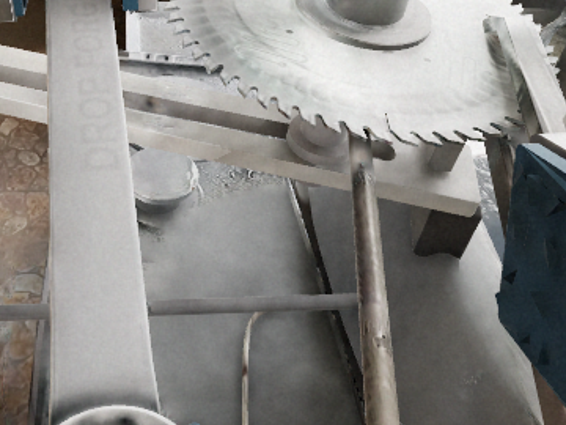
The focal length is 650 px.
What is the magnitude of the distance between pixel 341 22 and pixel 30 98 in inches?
7.97

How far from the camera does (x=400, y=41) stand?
33.0 centimetres

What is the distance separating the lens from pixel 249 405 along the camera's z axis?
0.489 meters

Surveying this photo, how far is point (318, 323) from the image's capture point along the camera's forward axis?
55.2cm

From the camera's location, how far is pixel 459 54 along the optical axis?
340 mm

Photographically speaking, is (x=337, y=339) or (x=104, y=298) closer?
(x=104, y=298)

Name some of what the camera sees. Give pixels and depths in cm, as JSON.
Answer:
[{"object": "circular saw blade", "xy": [244, 36], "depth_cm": 31.5}, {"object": "silver combination wrench", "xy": [91, 222], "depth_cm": 12.7}]

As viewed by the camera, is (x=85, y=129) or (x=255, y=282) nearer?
(x=85, y=129)

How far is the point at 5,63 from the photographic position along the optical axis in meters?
0.415

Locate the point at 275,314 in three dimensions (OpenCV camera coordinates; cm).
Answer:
(-0.7, 8.3, 54.8)

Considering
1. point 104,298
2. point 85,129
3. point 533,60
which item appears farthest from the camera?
point 533,60

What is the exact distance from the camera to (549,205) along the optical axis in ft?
0.218

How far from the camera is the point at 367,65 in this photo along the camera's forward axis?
0.318 meters

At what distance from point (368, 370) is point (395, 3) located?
188mm

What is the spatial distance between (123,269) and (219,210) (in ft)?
1.605

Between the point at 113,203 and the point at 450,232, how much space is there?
0.335 meters

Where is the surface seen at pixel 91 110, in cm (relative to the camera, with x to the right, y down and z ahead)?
(-4.3, -2.3, 14.3)

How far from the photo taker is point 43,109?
1.298ft
